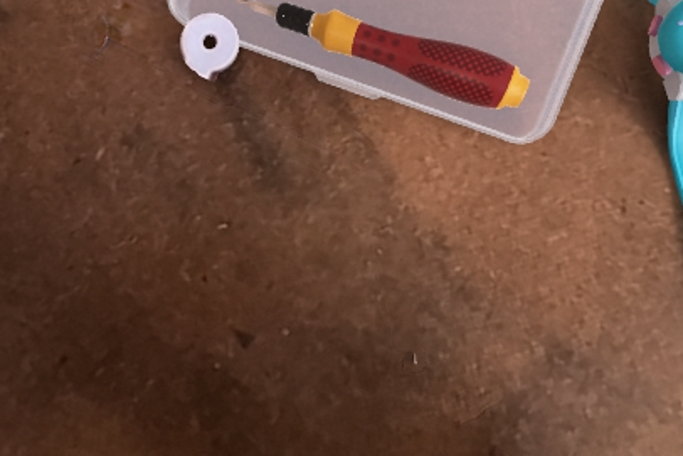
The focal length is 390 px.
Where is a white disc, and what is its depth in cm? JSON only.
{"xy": [209, 26], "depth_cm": 16.3}
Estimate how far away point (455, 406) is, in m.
0.148
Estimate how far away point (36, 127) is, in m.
0.167
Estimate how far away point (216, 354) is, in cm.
15.1
